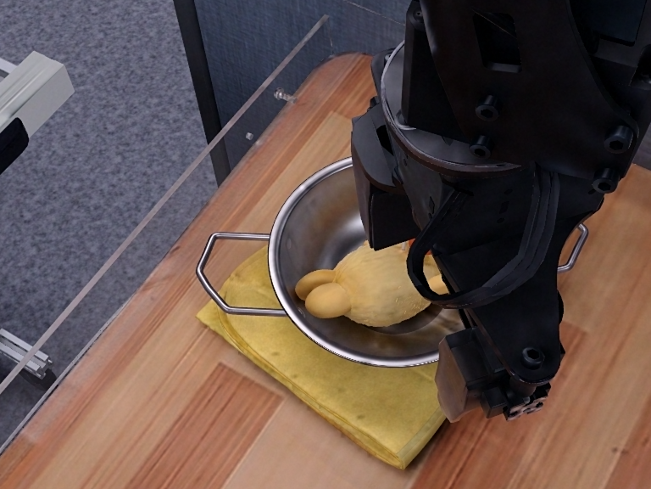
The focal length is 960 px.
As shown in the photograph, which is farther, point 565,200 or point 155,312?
point 155,312

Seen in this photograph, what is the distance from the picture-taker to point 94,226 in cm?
116.4

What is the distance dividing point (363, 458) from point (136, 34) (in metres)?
1.087

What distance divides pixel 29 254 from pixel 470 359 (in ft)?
3.254

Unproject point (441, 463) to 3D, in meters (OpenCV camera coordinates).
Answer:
(0.043, 0.081, 0.356)

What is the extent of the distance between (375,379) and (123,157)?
90.7cm

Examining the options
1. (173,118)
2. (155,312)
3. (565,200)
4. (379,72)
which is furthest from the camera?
(173,118)

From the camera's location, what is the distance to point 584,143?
0.559ft

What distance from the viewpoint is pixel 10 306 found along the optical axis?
110.7cm

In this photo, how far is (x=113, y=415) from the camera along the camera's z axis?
0.373 meters

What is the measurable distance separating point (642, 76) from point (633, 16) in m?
0.010

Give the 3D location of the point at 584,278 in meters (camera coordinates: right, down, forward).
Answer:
(0.108, 0.014, 0.396)

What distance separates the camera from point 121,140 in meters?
1.236

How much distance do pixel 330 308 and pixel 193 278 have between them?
72mm

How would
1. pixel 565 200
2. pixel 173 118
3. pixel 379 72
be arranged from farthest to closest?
pixel 173 118 → pixel 379 72 → pixel 565 200

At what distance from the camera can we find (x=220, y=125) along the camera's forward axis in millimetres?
685

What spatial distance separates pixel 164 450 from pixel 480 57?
0.810ft

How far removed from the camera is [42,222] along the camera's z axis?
3.839 ft

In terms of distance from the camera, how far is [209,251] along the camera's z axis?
1.218ft

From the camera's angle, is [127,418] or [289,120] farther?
[289,120]

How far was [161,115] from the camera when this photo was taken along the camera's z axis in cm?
125.6

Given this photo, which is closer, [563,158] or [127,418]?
[563,158]

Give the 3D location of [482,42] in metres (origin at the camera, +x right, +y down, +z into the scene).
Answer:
(0.026, -0.034, 0.160)
